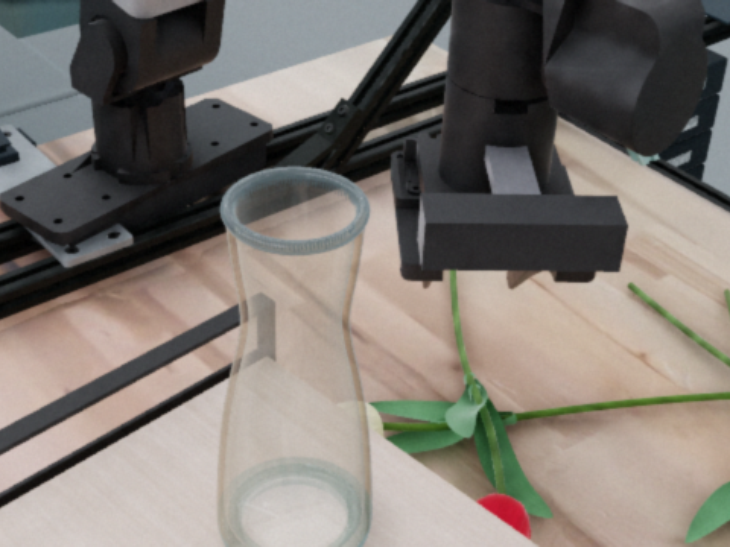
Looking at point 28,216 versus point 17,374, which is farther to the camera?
point 28,216

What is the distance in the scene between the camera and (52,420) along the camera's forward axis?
0.490 meters

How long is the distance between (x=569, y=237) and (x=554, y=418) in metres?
0.224

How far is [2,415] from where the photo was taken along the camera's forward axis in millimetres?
754

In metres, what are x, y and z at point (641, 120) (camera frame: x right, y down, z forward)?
(0.119, -0.066, 0.552)

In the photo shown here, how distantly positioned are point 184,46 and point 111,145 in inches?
3.74

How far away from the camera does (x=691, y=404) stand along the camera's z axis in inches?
30.73

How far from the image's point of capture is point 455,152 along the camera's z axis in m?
0.634

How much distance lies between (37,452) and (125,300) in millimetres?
146

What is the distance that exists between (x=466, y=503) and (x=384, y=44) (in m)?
0.733

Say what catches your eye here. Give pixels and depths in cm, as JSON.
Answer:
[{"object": "clear glass vase", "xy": [283, 496], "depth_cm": 44.4}]

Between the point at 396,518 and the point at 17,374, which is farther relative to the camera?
the point at 17,374

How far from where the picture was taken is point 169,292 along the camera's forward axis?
2.808 ft

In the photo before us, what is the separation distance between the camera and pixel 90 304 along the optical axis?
0.842m

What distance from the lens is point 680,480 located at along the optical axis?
727 mm

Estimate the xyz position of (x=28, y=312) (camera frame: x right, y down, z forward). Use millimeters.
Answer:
(-215, 25, 834)

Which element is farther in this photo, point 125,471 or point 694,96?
point 694,96

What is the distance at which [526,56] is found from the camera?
59.3cm
